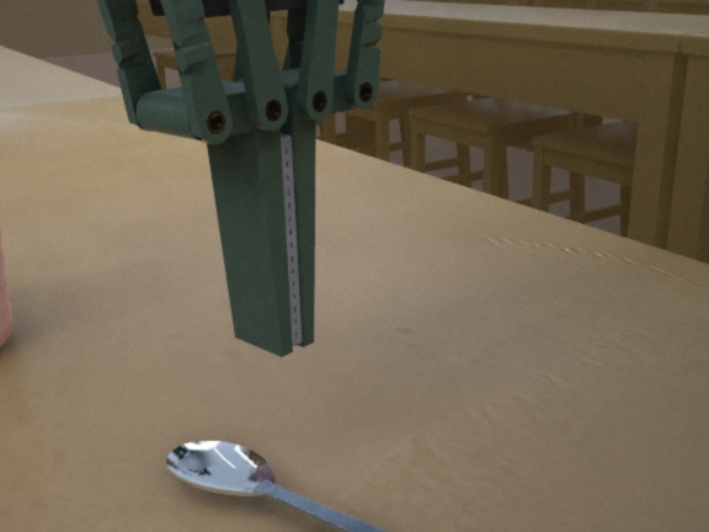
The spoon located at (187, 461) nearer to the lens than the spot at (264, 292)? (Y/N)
N.
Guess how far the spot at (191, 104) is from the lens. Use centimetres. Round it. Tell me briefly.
21 cm or so.
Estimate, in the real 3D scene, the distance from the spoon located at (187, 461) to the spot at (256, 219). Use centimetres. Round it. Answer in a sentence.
I'd say 10 cm.
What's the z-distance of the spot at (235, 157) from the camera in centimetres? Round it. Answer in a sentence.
It's about 24 cm away.
